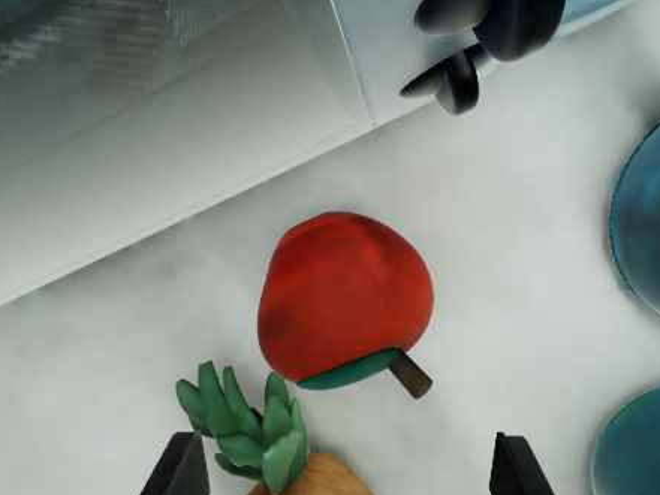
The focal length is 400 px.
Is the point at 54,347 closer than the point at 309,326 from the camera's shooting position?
No

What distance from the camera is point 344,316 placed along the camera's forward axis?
152 millimetres

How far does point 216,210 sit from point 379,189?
9.4 cm

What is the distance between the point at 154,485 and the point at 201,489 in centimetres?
2.1

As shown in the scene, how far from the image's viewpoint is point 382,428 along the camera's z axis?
0.780 ft

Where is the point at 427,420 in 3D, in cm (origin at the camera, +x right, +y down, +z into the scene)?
(5.8, 10.2, 23.3)

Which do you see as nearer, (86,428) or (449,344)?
(449,344)

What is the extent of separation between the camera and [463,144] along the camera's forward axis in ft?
0.680

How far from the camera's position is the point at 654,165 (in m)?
0.173

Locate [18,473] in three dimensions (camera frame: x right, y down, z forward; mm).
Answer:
(-206, 150, 283)

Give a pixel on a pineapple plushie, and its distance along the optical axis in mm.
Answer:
(282,476), 194 mm

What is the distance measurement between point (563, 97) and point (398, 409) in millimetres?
193

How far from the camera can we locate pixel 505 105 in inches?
7.91

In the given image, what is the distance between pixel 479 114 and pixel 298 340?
0.147m

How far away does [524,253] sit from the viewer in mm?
210

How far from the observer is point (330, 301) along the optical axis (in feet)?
0.501

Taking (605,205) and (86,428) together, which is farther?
(86,428)

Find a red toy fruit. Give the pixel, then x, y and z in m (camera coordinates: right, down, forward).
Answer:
(313, 331), at (-0.006, 0.032, 0.153)

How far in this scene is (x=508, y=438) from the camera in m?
0.109
